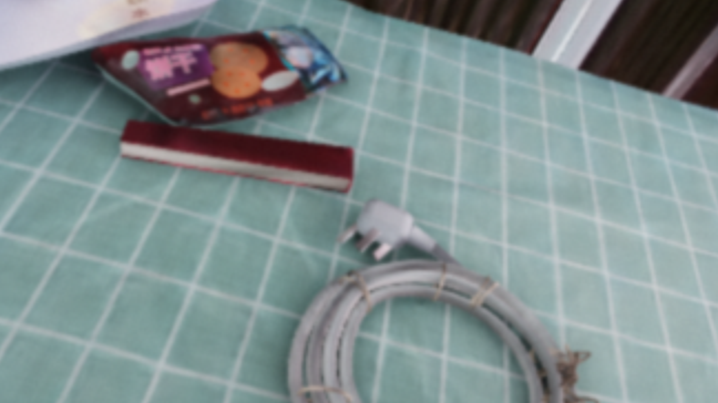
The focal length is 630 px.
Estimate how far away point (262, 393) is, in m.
0.338
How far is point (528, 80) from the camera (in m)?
0.595
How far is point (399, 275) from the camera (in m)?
0.388
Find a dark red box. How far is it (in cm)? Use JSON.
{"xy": [322, 158], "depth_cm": 44.1}
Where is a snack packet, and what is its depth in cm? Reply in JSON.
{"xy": [191, 76], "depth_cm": 45.0}
